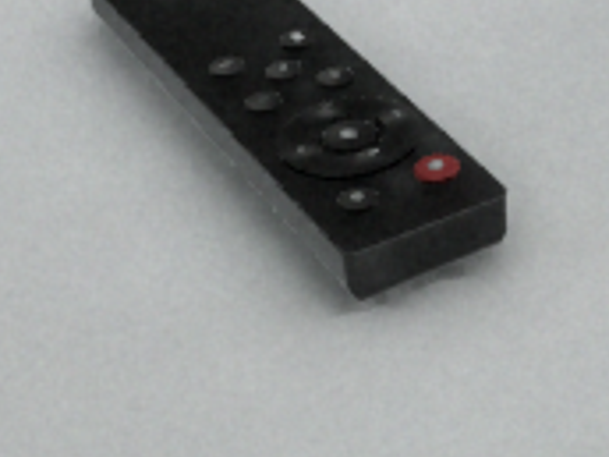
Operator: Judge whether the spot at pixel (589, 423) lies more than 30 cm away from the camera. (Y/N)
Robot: Y.
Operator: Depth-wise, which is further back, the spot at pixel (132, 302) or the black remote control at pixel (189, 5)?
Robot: Checking the spot at pixel (132, 302) against the black remote control at pixel (189, 5), the farther from the camera turns out to be the black remote control at pixel (189, 5).
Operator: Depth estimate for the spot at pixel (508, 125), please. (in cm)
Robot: From the lens, the spot at pixel (508, 125) is about 49.2 cm away.
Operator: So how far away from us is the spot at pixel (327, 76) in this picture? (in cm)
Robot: The distance between the camera and the spot at pixel (327, 76) comes out to 48.8 cm.
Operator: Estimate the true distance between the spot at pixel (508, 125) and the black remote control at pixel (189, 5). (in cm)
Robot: Measured in 3D, the distance from the spot at pixel (508, 125) to the black remote control at pixel (189, 5) is 8.8 cm.
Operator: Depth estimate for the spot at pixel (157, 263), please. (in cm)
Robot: The scene depth at the spot at pixel (157, 263) is 46.7 cm.
